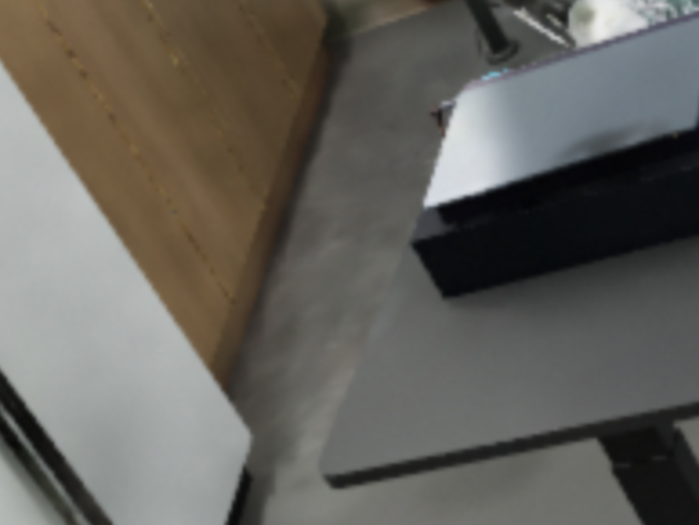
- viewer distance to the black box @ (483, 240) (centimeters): 275
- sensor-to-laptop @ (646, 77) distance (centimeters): 272
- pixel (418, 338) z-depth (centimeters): 279
